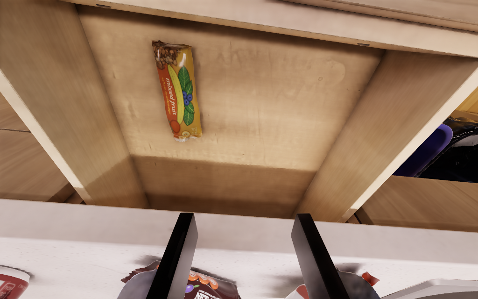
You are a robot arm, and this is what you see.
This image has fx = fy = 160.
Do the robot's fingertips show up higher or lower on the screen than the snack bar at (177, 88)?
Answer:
lower
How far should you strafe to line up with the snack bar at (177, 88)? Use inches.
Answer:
left by 3.0 in
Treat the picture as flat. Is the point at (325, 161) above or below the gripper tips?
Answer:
above
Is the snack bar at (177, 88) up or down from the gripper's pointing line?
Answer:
up
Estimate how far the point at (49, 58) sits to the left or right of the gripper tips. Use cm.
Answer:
left by 17.6 cm
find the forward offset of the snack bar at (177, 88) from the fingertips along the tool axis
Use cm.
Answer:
13.1 cm
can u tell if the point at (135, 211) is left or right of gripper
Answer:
left
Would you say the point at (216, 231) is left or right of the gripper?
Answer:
left
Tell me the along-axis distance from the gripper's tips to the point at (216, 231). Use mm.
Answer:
37 mm
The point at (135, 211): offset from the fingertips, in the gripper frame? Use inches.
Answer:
left by 4.5 in; down by 2.4 in; forward by 2.0 in
